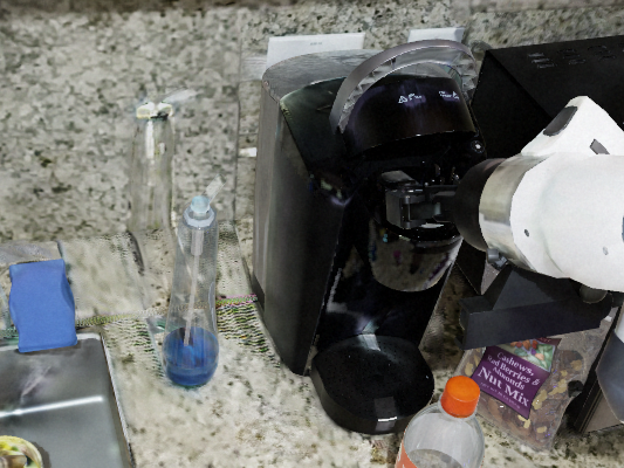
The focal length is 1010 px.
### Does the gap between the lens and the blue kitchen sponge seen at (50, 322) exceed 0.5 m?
yes

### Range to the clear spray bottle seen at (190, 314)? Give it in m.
1.007 m

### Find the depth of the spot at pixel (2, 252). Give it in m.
1.191 m

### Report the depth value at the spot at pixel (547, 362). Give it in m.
1.018 m

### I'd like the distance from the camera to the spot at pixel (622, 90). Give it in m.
1.081 m

